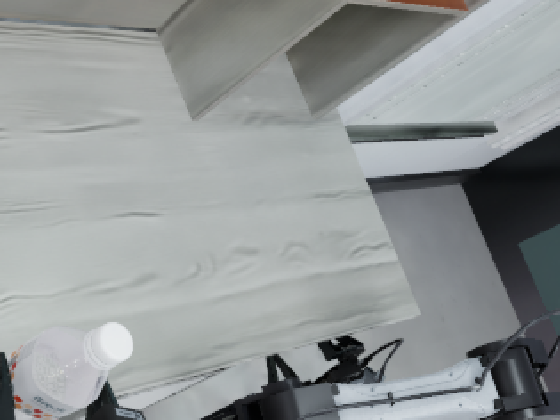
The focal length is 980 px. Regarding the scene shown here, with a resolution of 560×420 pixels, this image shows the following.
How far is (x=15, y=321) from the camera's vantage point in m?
0.969

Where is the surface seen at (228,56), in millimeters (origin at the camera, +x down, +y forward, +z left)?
(-189, 1250, 66)

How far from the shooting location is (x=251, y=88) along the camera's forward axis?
4.668 feet

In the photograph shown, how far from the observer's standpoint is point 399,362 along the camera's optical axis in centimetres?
263.6

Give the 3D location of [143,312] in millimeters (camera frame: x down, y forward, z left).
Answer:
(115, 1097, 154)

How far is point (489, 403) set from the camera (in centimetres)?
107.1

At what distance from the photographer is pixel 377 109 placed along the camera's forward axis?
224.1 cm

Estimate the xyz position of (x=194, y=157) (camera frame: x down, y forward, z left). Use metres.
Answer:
(-0.067, 1.273, 0.110)

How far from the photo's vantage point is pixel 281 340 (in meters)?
1.240

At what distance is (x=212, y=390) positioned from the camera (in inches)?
83.38

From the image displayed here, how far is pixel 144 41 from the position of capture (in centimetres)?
130.2

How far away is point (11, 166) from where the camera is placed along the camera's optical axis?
105.4 cm
